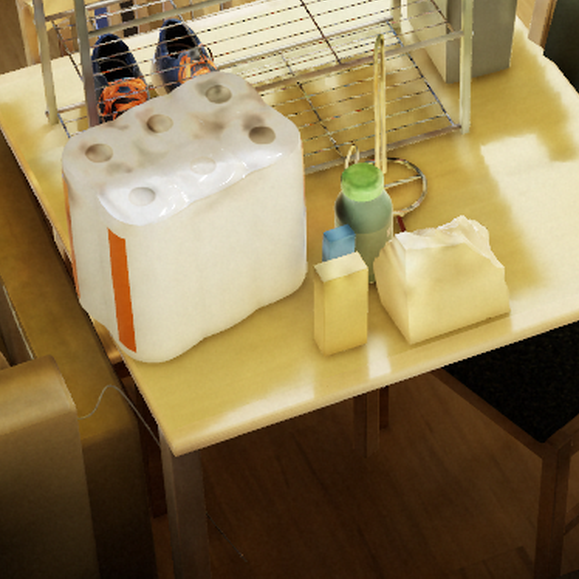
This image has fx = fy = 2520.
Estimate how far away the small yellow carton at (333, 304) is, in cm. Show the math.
Actual span ≈ 7.7 cm
Edges: (314, 304), (366, 304)
Apparent span = 366 − 314 = 52 px
Depth = focal length × actual span ÷ apparent span = 2520 × 7.7 ÷ 52 = 373.2 cm
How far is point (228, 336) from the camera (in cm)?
379.0
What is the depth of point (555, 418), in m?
4.058
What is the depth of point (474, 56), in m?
4.150
